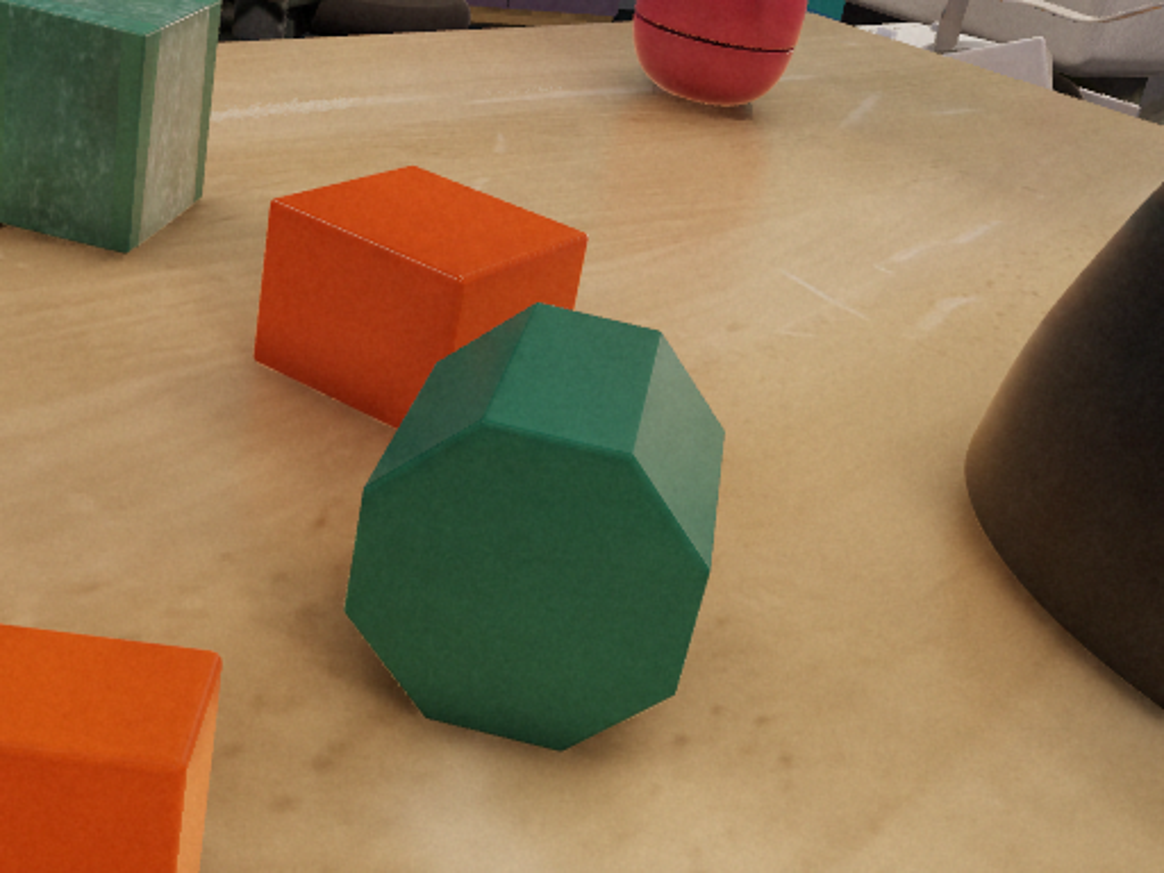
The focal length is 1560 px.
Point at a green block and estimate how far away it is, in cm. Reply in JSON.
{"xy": [508, 612], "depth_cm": 16.4}
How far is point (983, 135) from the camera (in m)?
0.515
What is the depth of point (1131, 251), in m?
0.236
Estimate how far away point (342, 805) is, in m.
0.156
